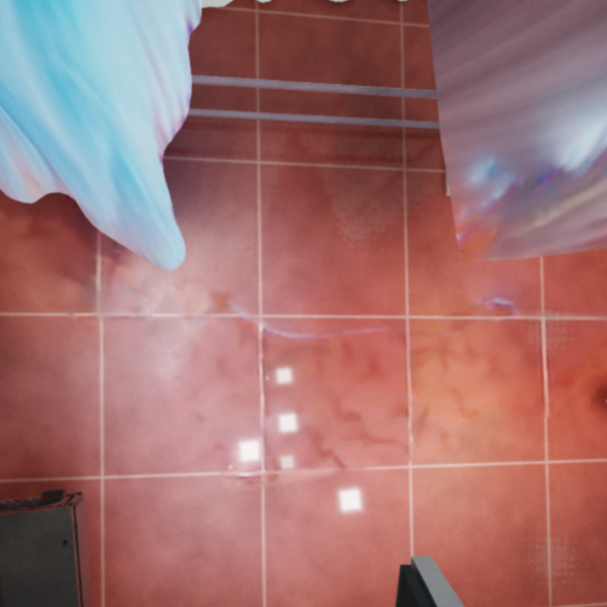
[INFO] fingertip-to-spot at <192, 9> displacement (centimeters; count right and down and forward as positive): (-2.0, -20.3, +31.0)
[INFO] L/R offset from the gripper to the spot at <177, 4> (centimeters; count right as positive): -3.0
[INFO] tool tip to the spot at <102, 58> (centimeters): 41.6
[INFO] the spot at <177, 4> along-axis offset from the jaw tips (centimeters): 31.2
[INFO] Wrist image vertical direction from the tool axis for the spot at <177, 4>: up
